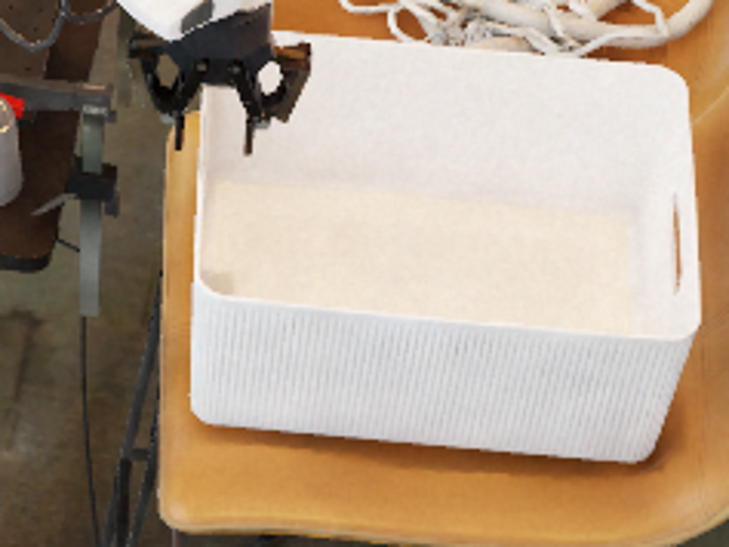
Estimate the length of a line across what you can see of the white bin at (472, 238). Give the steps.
Actual size ≈ 32.5 cm
Edges: (430, 445), (465, 49)
Size in pixels = √((465 − 430)² + (445 − 49)²) = 398 px
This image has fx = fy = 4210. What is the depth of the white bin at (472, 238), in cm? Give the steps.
Distance from the camera = focal length × actual size ÷ size in pixels = 4210 × 32.5 ÷ 398 = 343.8 cm
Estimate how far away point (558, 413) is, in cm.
320.8
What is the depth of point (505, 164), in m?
3.415
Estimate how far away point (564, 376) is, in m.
3.173
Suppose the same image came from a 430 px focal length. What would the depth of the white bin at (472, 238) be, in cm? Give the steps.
Distance from the camera = focal length × actual size ÷ size in pixels = 430 × 32.5 ÷ 398 = 35.1 cm
